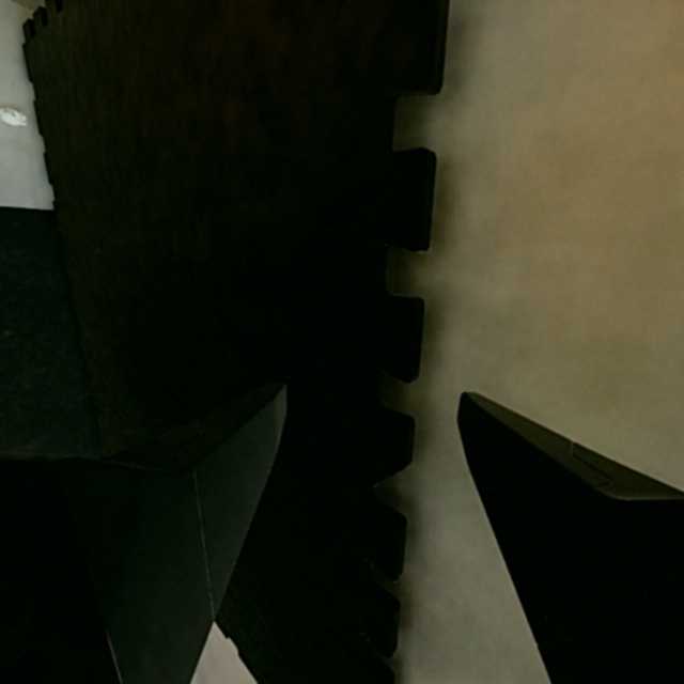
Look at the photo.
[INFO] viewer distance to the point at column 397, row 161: 13.9 centimetres.
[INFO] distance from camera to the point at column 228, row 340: 25.2 centimetres.
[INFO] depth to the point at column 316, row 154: 16.5 centimetres.
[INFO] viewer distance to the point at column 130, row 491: 4.2 centimetres.
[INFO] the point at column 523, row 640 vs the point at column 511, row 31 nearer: The point at column 511, row 31.
